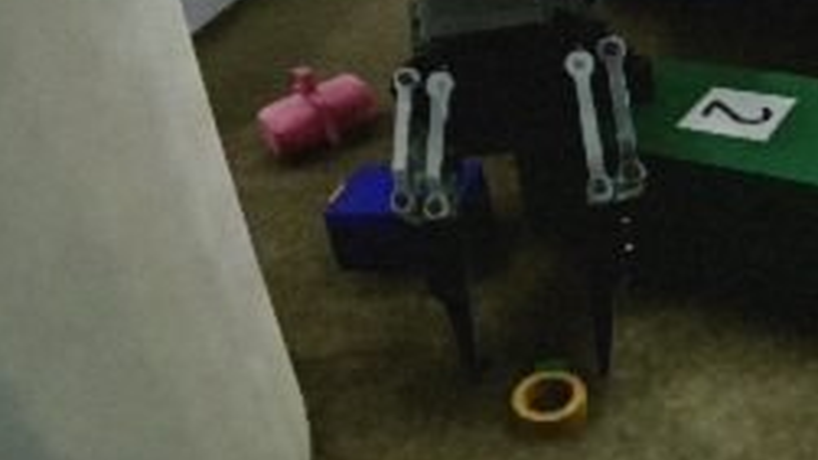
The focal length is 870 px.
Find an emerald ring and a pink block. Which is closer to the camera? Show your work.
Emerald ring: at (558, 376), depth ≈ 31.2 cm
Pink block: at (288, 128), depth ≈ 52.2 cm
Compare the depths: 31.2 < 52.2
Answer: emerald ring
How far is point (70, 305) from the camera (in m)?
0.181
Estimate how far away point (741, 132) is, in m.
0.330
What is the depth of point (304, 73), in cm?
52.5
